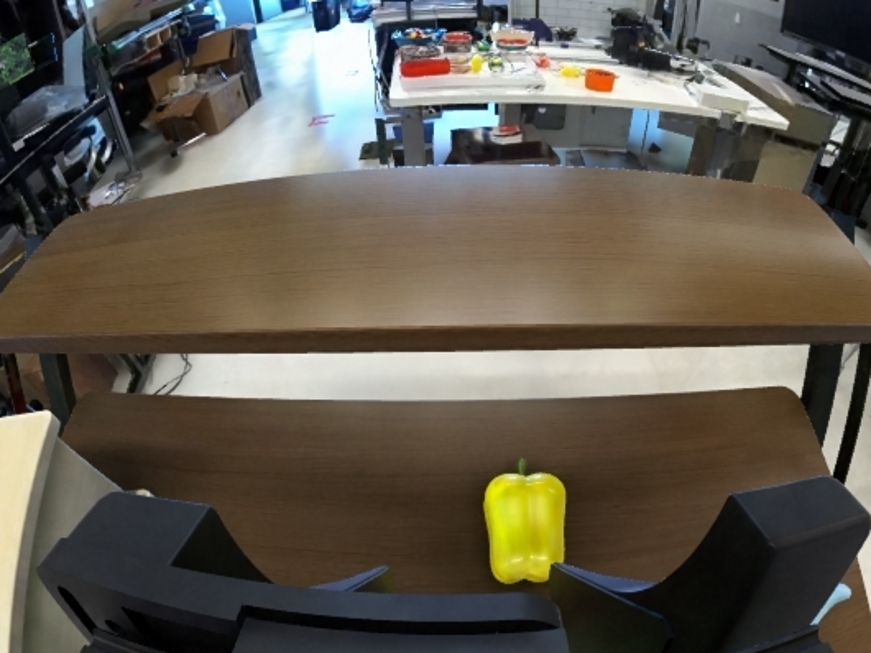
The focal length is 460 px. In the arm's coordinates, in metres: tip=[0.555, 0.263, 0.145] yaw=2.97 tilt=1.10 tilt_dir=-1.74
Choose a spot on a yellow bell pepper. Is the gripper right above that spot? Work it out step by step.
Yellow bell pepper: at (520, 522)
Spot straight below the gripper: (471, 613)
Gap right in the image ≈ 0.025 m
Gap up in the image ≈ 0.041 m
Image right, in the arm's axes = (cos(yaw), sin(yaw)) = (cos(2.97), sin(2.97)) = (-0.985, 0.171)
Image up, in the arm's axes = (-sin(yaw), cos(yaw)) = (-0.171, -0.985)
Move = gap right × image right + gap up × image up = 0.025 × (-0.985, 0.171) + 0.041 × (-0.171, -0.985) = (-0.032, -0.036) m
Target = tip + move = (0.555, 0.263) + (-0.032, -0.036) = (0.523, 0.227) m
Length of the move = √((-0.032)² + (-0.036)²) = 0.048 m
Lined up (within 0.02 m)? 0.048 ≥ 0.02, so no
